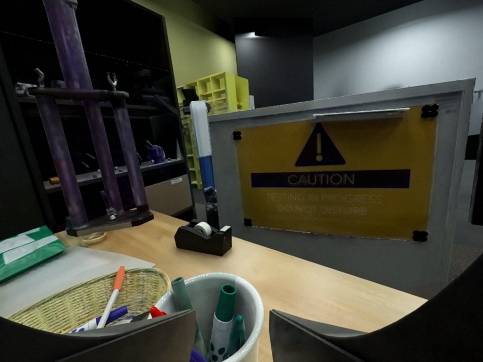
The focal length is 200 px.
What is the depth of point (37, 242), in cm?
51.6
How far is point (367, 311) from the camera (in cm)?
29.7
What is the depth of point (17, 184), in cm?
91.9
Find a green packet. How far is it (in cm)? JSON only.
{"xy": [17, 255], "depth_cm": 46.9}
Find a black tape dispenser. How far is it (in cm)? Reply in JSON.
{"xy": [222, 242], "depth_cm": 45.4}
